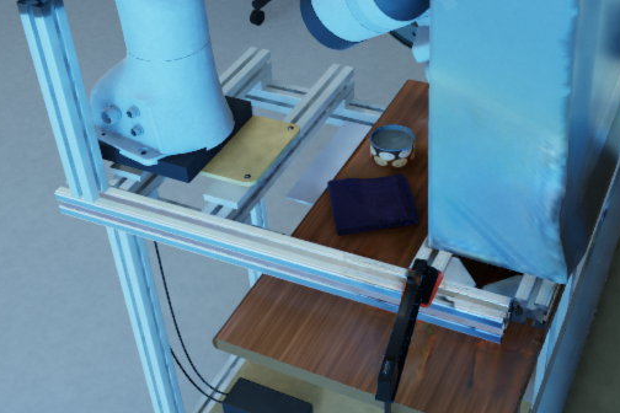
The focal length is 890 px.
Q1. Measured side to side, is the patterned round container larger than 3 cm?
A1. Yes

Q2. How wide does the hand have to open to take the dark folded cloth?
A2. 11 cm

Q3. What's the camera depth reading for the dark folded cloth?
A3. 121 cm

